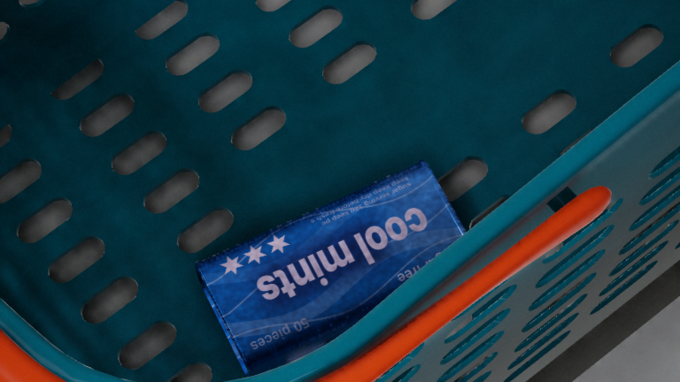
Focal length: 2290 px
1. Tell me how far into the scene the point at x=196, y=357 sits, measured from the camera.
27.6 inches.
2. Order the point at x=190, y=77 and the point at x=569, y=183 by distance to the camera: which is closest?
The point at x=569, y=183.
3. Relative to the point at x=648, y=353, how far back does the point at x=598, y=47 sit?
7.9 inches.
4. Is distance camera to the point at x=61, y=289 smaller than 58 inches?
Yes.
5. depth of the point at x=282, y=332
27.0 inches.
